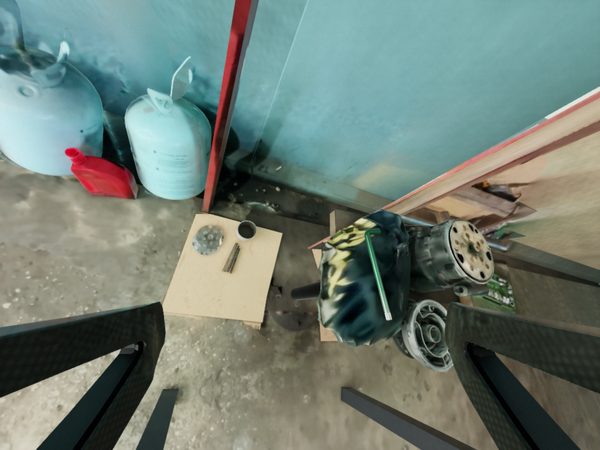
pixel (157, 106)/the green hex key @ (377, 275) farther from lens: pixel (157, 106)
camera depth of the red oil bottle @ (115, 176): 652 millimeters
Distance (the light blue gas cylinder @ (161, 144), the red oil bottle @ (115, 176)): 187 millimeters
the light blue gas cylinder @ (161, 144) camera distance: 609 millimeters
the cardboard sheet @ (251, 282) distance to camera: 857 millimeters
